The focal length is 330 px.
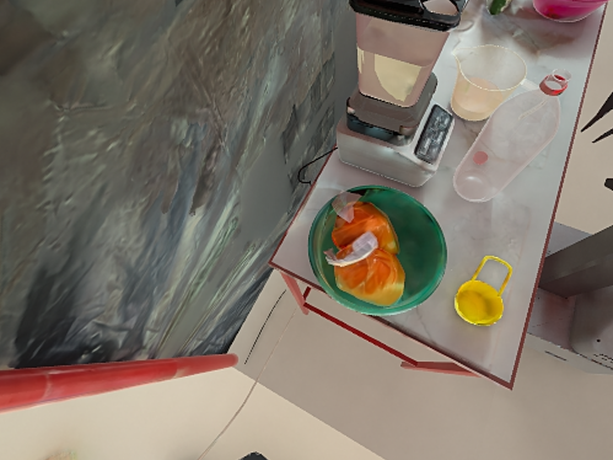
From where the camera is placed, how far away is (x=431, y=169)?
0.721 metres

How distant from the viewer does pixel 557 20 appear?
959 mm

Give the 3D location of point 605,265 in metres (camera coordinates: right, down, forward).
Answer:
(0.895, 0.100, 1.067)

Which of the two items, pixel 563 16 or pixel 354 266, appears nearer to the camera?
pixel 354 266

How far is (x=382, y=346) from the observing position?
1.299 m

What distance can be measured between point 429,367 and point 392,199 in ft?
2.154

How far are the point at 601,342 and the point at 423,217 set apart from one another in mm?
990

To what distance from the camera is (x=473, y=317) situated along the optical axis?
703mm

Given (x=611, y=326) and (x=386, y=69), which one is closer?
(x=386, y=69)

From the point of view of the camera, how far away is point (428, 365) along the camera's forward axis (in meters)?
1.128

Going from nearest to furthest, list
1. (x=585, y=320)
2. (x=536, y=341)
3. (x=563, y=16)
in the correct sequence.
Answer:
(x=563, y=16)
(x=585, y=320)
(x=536, y=341)

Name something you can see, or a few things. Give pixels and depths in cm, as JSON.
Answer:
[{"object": "empty clear plastic bottle", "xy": [528, 121], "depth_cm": 54.0}, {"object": "clear plastic pitcher", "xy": [478, 96], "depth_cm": 77.4}, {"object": "black lidded blender jar", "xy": [387, 54], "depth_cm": 53.0}]

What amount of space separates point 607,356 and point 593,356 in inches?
1.94

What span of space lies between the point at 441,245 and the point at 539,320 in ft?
3.250

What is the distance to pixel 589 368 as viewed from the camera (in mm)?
1386

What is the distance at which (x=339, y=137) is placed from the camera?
73.7cm

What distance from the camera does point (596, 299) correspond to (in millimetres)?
1266

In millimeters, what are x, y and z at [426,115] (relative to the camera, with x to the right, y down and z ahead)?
(264, -254, 734)
